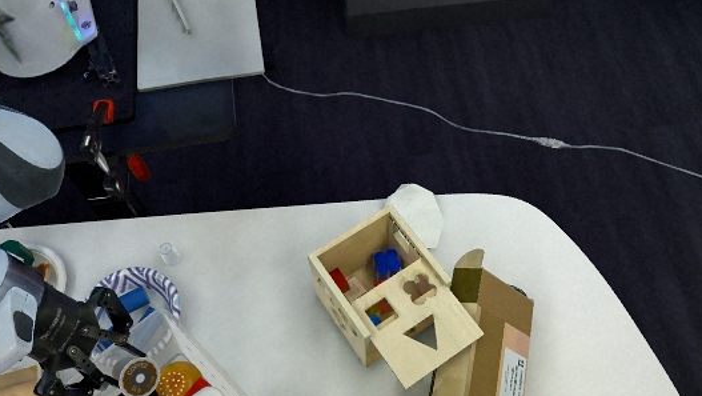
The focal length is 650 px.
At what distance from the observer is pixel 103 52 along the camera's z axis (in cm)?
101.2

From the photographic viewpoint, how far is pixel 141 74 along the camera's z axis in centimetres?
102.8

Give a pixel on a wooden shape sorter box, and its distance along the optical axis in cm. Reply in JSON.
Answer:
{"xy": [417, 286], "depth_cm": 98.0}

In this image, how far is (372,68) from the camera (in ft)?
7.149

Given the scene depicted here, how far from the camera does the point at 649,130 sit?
6.640 ft

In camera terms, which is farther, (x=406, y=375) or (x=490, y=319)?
(x=490, y=319)

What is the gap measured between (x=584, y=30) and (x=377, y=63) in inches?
28.70

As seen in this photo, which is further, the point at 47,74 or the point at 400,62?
the point at 400,62

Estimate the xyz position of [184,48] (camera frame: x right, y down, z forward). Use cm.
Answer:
(-26.6, -23.9, 105.0)

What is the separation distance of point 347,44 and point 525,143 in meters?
0.696

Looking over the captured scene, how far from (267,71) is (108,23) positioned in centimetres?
112.7

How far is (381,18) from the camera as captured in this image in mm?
2181

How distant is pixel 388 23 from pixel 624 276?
3.639ft

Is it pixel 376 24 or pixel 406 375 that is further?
pixel 376 24

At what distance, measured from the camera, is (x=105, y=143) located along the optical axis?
3.207 ft

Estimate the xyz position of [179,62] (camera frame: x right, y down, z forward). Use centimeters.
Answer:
(-27.1, -21.5, 103.7)

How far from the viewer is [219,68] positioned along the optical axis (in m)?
1.027

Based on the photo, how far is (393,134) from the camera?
2.049 m
